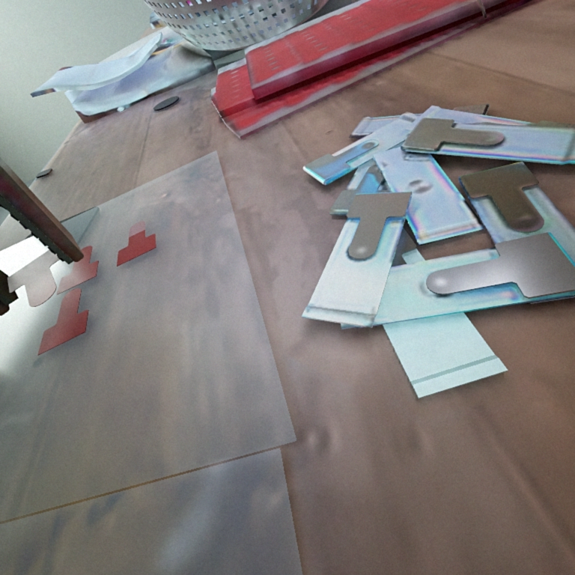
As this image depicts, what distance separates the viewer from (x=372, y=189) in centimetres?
14.7

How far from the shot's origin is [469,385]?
0.278 feet

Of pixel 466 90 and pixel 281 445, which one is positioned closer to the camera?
pixel 281 445

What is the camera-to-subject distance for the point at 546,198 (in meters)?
0.12

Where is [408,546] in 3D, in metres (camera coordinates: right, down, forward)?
(0.024, 0.052, 0.068)

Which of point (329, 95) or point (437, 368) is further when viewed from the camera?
point (329, 95)

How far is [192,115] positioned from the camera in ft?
1.06

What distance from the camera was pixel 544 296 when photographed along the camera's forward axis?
3.52 inches

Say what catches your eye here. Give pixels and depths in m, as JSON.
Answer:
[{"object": "crumpled white packaging", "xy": [102, 90], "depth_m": 0.456}, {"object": "flat rectangular packet", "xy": [364, 268], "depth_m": 0.112}]

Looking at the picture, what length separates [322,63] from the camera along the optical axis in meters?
0.25

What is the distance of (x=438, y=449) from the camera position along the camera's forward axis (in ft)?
0.26

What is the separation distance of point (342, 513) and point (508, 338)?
0.199 feet

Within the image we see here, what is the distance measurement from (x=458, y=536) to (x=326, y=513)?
0.087 ft

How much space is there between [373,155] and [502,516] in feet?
0.46

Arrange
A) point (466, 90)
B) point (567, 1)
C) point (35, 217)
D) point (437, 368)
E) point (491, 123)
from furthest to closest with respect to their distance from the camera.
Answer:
point (567, 1)
point (466, 90)
point (491, 123)
point (35, 217)
point (437, 368)

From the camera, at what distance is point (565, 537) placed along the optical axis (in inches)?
2.44

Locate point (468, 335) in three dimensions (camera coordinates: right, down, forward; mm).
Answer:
(49, 13, 92)

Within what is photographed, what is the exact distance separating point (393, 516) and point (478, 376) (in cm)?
3.8
